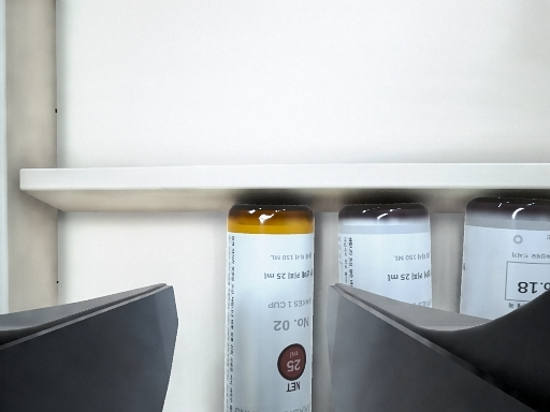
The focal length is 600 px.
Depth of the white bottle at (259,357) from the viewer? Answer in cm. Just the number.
15.3
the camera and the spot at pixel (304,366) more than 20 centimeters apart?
No.
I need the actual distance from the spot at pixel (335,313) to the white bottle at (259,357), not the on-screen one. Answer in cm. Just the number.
5.5
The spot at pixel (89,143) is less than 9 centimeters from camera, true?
No.
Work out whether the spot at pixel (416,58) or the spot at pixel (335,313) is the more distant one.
spot at pixel (416,58)
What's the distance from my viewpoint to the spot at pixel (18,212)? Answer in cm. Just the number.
17.0
